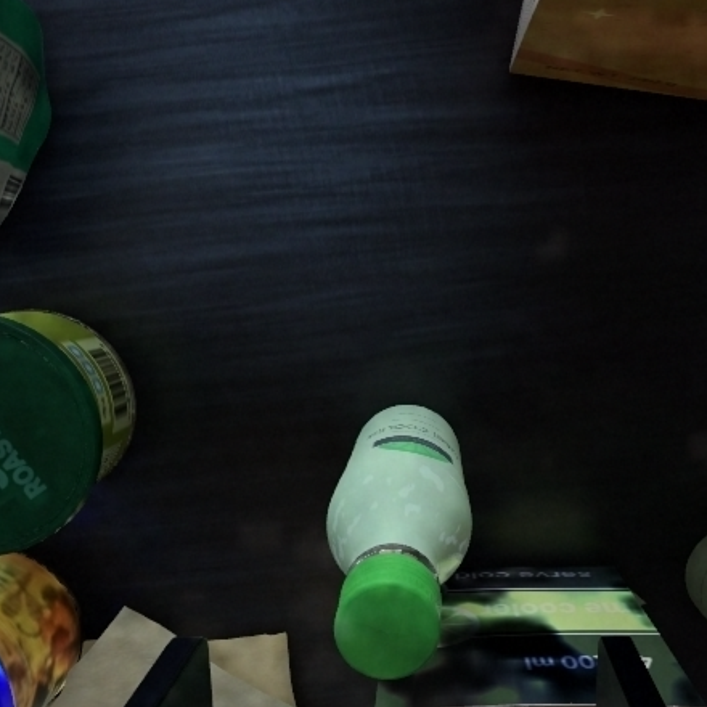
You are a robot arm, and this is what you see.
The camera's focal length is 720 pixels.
In the left-right direction, how far is the spot at pixel <113, 641> from the fingers, in millimeters? -> left 139
how far do the fingers have to go forward to get to the spot at pixel <113, 641>
In millimeters, please. Just the number. -> 140
From the fingertips, how far forward (along the gripper axis) is the spot at pixel <16, 577>, in millimeters? Just the number. -> 138
Would the gripper have to move left or right to meet the spot at pixel <16, 577>? -> left
